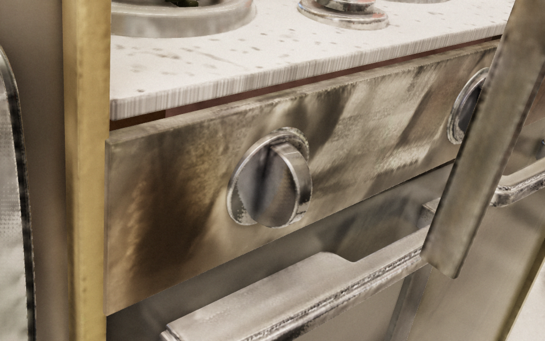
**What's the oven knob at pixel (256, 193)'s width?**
3.6 centimetres

